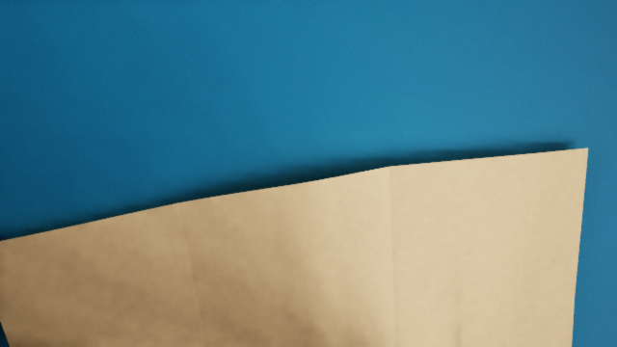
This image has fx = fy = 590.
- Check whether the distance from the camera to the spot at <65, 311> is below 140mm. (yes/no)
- Yes
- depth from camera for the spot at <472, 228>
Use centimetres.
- Approximately 9.7cm.
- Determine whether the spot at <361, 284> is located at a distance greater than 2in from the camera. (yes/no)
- Yes
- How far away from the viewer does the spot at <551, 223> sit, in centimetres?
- The depth is 9.8cm.
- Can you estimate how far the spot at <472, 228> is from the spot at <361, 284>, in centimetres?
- That's roughly 2.1cm.
